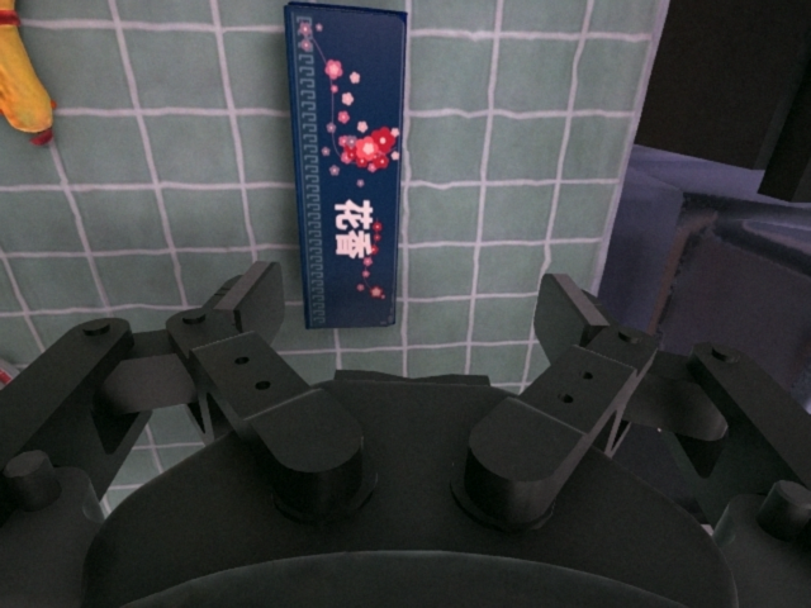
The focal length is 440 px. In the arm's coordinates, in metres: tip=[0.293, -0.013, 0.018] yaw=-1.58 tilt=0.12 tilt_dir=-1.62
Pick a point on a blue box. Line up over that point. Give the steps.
Blue box: pixel (352, 107)
Spot straight below the gripper: (389, 214)
Gap right in the picture ≈ -0.018 m
Gap up in the picture ≈ 0.052 m
Picture right, in the arm's axes = (cos(yaw), sin(yaw)) = (cos(-1.58), sin(-1.58)) = (-0.009, -1.000)
Picture up, in the arm's axes = (-sin(yaw), cos(yaw)) = (1.000, -0.009)
Move = gap right · picture right + gap up · picture up = -0.018 · (-0.009, -1.000) + 0.052 · (1.000, -0.009) = (0.052, 0.018) m
Goal = tip + move = (0.293, -0.013) + (0.052, 0.018) = (0.345, 0.005) m
Distance to move = √(0.052² + 0.018²) = 0.055 m
Lined up before moving (within 0.02 m)? 0.055 ≥ 0.02, so no
